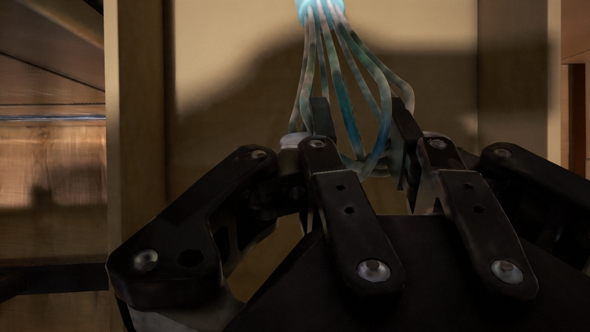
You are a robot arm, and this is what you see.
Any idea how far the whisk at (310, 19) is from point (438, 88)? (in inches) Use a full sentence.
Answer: Taking depth into account, the whisk at (310, 19) and point (438, 88) are 5.6 inches apart.
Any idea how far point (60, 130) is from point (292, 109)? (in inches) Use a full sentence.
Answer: Taking depth into account, point (60, 130) and point (292, 109) are 36.2 inches apart.
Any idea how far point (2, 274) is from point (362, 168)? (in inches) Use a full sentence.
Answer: Taking depth into account, point (2, 274) and point (362, 168) are 40.9 inches apart.
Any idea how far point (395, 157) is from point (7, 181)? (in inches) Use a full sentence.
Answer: Taking depth into account, point (395, 157) and point (7, 181) are 45.1 inches apart.
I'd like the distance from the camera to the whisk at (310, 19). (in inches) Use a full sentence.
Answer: From the lens, the whisk at (310, 19) is about 7.9 inches away.
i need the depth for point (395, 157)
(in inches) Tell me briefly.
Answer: The picture puts point (395, 157) at a depth of 5.9 inches.
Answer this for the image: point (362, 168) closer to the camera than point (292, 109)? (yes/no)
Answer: Yes
